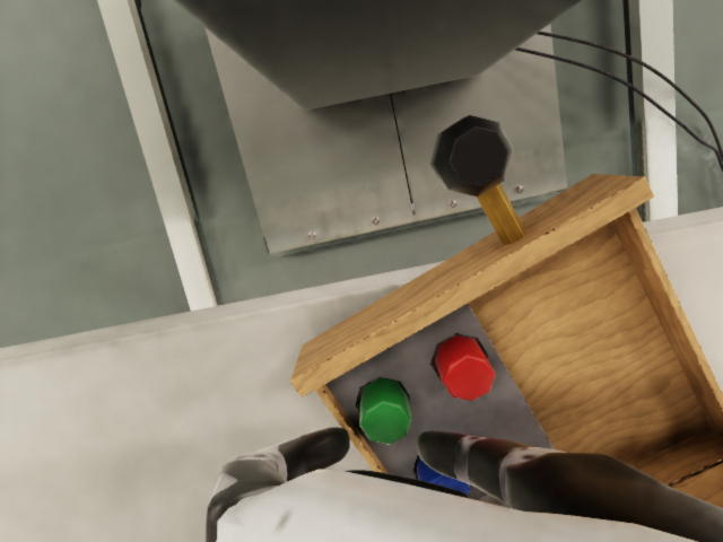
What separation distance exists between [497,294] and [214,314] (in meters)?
0.124

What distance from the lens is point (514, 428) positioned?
0.579ft

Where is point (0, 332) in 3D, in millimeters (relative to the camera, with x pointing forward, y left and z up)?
(1106, 923, -157)

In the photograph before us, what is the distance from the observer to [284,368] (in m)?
0.194

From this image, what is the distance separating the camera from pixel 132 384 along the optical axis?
196 millimetres

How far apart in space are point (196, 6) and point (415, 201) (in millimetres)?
706

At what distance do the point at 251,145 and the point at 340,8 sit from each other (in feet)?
2.062

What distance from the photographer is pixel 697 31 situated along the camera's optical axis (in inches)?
36.39

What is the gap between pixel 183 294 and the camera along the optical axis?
1.078 m

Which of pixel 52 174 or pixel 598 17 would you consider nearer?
pixel 598 17

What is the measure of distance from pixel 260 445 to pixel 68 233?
1.079 meters

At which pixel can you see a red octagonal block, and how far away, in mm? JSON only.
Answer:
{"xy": [459, 368], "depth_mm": 154}

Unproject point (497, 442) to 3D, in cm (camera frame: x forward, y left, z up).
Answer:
(12.7, -4.0, -5.0)

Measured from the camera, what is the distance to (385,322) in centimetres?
15.1

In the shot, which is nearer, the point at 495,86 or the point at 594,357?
the point at 594,357

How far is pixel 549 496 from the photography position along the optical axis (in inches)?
3.56

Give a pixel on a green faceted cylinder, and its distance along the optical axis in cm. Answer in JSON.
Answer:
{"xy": [393, 412], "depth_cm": 15.8}

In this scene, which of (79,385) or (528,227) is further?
(79,385)

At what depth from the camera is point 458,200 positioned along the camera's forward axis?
3.139 ft
